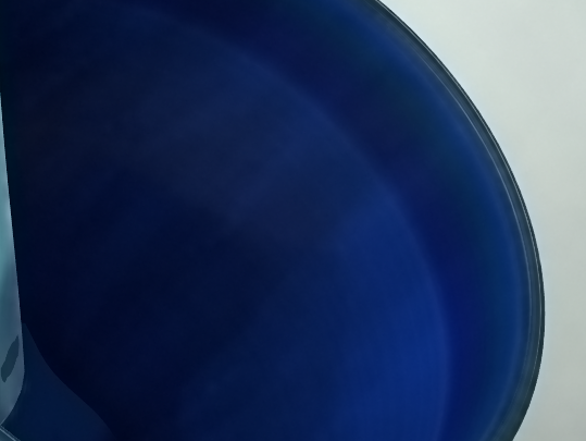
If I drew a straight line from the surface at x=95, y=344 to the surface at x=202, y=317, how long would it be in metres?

around 0.016 m

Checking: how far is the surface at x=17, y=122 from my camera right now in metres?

around 0.431 m

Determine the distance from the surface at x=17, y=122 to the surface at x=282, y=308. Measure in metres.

around 0.034 m

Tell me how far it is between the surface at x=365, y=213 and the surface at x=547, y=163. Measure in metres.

around 0.113 m

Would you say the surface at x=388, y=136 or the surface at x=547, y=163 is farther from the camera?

the surface at x=547, y=163

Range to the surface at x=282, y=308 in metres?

around 0.436 m

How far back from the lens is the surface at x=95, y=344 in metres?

around 0.453 m

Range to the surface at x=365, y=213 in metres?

around 0.424 m

